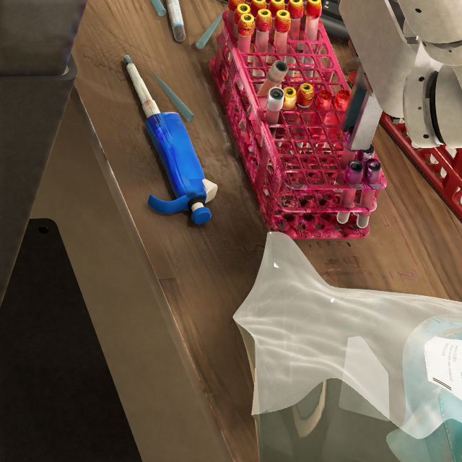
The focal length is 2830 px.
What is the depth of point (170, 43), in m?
2.87
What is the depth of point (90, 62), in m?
2.81
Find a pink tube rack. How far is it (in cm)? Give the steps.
Location: (275, 201)
Opposite edges: (237, 145), (336, 109)
Apparent size = √((336 − 237)² + (145 − 109)²) = 105 px
Physical size ≈ 10.6 cm
Distance from the camera = focal length × physical size ÷ apparent size = 2830 × 10.6 ÷ 105 = 285.7 cm
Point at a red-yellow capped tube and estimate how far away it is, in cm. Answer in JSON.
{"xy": [283, 29], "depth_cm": 278.8}
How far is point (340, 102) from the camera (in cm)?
276.6
